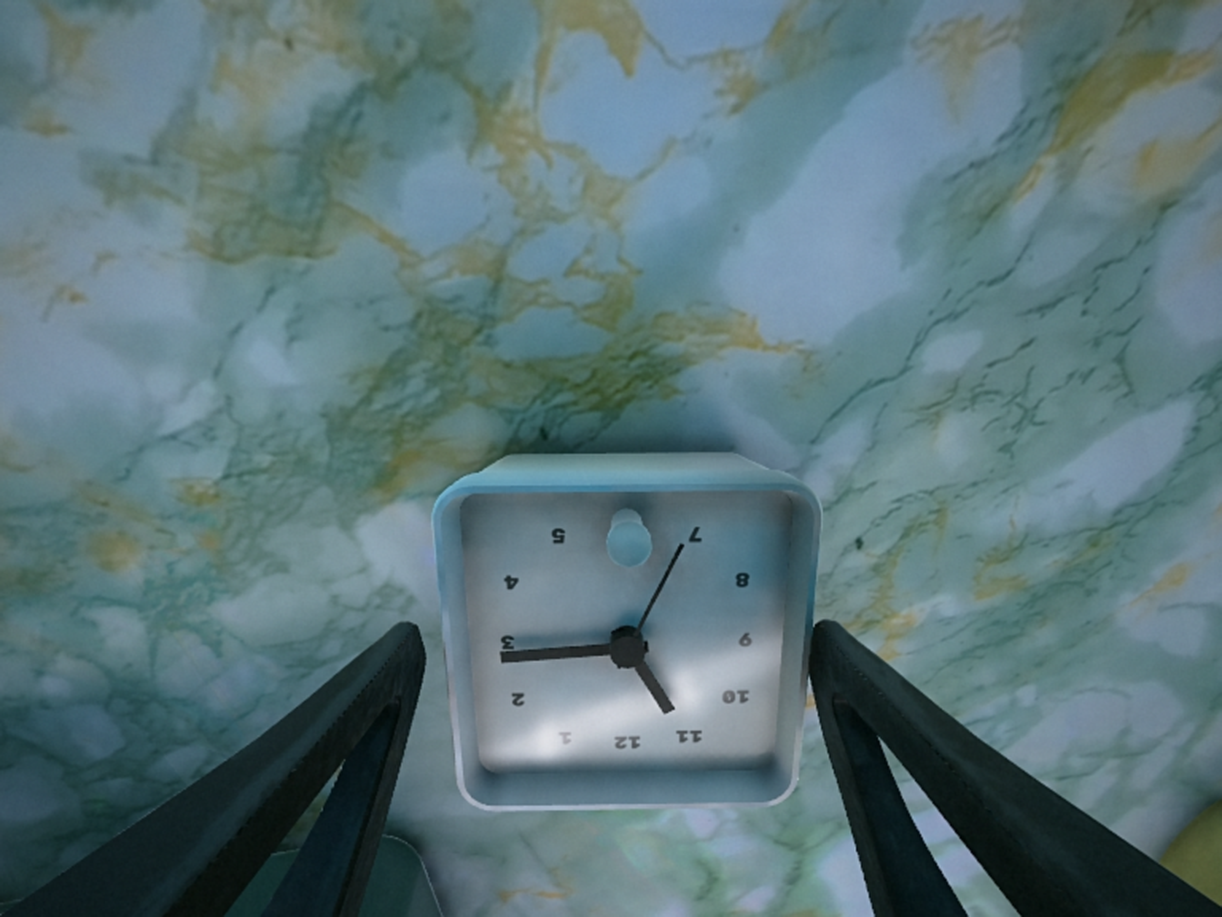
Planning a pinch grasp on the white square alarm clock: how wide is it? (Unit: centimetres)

8.1

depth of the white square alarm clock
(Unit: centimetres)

10.4

